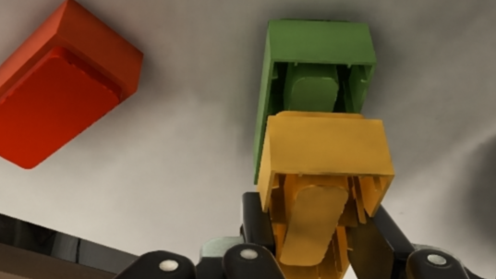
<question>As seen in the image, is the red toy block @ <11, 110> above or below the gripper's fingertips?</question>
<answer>above</answer>
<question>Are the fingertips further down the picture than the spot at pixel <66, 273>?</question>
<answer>no</answer>
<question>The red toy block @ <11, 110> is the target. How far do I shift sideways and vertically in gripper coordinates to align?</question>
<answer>98 millimetres left, 32 millimetres up</answer>
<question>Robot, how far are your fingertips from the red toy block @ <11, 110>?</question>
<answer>around 104 millimetres</answer>
